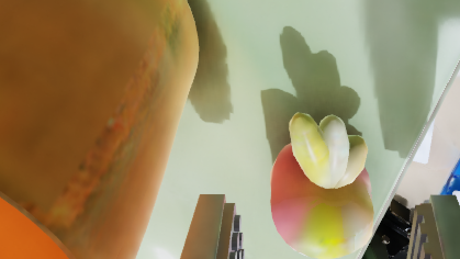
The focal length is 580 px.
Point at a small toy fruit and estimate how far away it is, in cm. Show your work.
Pixel: (317, 210)
Edges: (322, 119), (322, 258)
Span in the image = 258 − 119 = 139 px
Physical span ≈ 2.9 cm
Distance = focal length × physical span / span in the image = 580 × 2.9 / 139 = 12.1 cm
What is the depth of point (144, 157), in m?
0.084
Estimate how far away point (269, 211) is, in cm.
15.0
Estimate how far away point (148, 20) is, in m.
0.095
